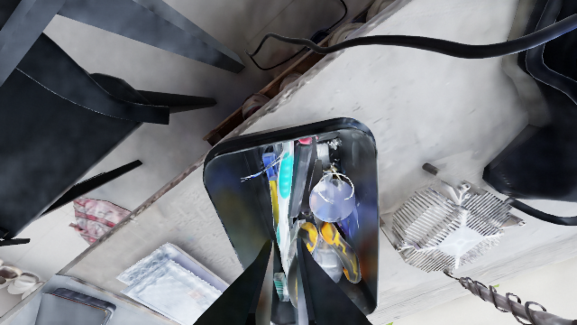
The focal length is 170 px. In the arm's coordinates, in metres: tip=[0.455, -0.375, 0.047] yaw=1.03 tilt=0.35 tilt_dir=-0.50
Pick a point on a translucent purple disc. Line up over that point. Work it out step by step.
Translucent purple disc: at (325, 205)
Spot straight below the gripper: (285, 231)
Offset right in the image ≈ 0.034 m
Offset up in the image ≈ 0.026 m
Image right, in the arm's axes = (cos(yaw), sin(yaw)) = (cos(1.03), sin(1.03)) = (0.515, 0.857)
Image up, in the arm's axes = (-sin(yaw), cos(yaw)) = (-0.857, 0.515)
Move = offset right * image right + offset up * image up = 0.034 * (0.515, 0.857) + 0.026 * (-0.857, 0.515) = (-0.005, 0.043) m
Goal = tip + move = (0.455, -0.375) + (-0.005, 0.043) = (0.450, -0.332) m
Distance to move = sqrt((-0.005)^2 + 0.043^2) = 0.043 m
Lined up already (within 0.02 m)? 0.043 >= 0.02, so no
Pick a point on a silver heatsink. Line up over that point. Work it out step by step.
Silver heatsink: at (459, 203)
Spot straight below the gripper: (285, 231)
Offset right in the image ≈ 0.139 m
Offset up in the image ≈ 0.035 m
Image right, in the arm's axes = (cos(yaw), sin(yaw)) = (cos(1.03), sin(1.03)) = (0.515, 0.857)
Image up, in the arm's axes = (-sin(yaw), cos(yaw)) = (-0.857, 0.515)
Move = offset right * image right + offset up * image up = 0.139 * (0.515, 0.857) + 0.035 * (-0.857, 0.515) = (0.042, 0.137) m
Goal = tip + move = (0.455, -0.375) + (0.042, 0.137) = (0.497, -0.238) m
Distance to move = sqrt(0.042^2 + 0.137^2) = 0.143 m
Lined up already (within 0.02 m)? 0.143 >= 0.02, so no
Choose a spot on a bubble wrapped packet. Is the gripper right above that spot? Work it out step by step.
Bubble wrapped packet: at (178, 290)
Spot straight below the gripper: (285, 231)
Offset right in the image ≈ -0.122 m
Offset up in the image ≈ -0.090 m
Image right, in the arm's axes = (cos(yaw), sin(yaw)) = (cos(1.03), sin(1.03)) = (0.515, 0.857)
Image up, in the arm's axes = (-sin(yaw), cos(yaw)) = (-0.857, 0.515)
Move = offset right * image right + offset up * image up = -0.122 * (0.515, 0.857) + (-0.090) * (-0.857, 0.515) = (0.014, -0.151) m
Goal = tip + move = (0.455, -0.375) + (0.014, -0.151) = (0.469, -0.526) m
Distance to move = sqrt(0.014^2 + (-0.151)^2) = 0.152 m
Lined up (within 0.02 m)? 0.152 >= 0.02, so no
